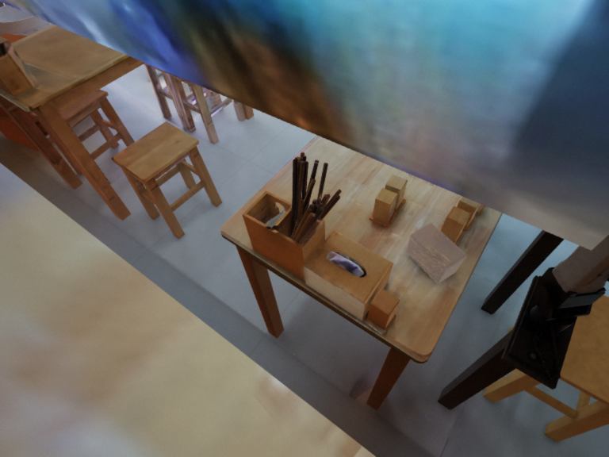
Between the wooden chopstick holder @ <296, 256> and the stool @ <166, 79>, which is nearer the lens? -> The wooden chopstick holder.
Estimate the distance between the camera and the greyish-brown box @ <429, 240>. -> 0.798 m.
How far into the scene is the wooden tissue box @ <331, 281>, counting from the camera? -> 0.743 m.
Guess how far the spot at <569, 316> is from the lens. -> 0.658 m.
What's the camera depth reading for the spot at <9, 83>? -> 1.355 m.
